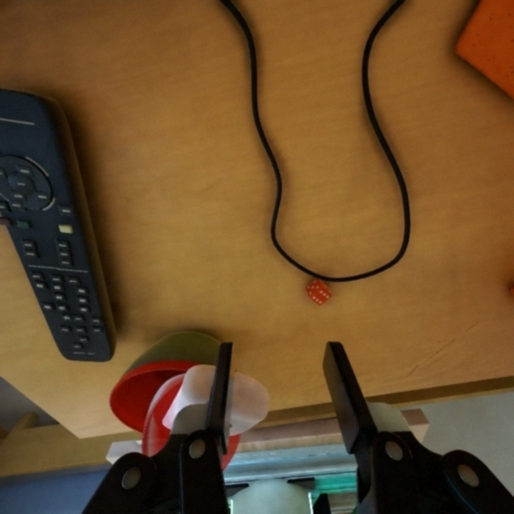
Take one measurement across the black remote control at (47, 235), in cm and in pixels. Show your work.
Actual size: about 20.3 cm
Edges: (15, 90), (76, 360)
Size in the image = sqrt((76 - 15)^2 + (360 - 90)^2) = 277 px
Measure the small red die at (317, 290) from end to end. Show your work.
Actual size: about 2.0 cm
Edges: (311, 282), (325, 301)
Size in the image = sqrt((325 - 311)^2 + (301 - 282)^2) = 24 px
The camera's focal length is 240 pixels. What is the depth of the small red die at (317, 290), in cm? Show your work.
Distance = focal length * actual size / size in the image = 240 * 2.0 / 24 = 20.0 cm
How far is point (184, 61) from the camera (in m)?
0.134
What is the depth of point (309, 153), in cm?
16.1
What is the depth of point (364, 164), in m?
0.165
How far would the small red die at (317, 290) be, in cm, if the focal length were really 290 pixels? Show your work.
Distance = focal length * actual size / size in the image = 290 * 2.0 / 24 = 24.2 cm
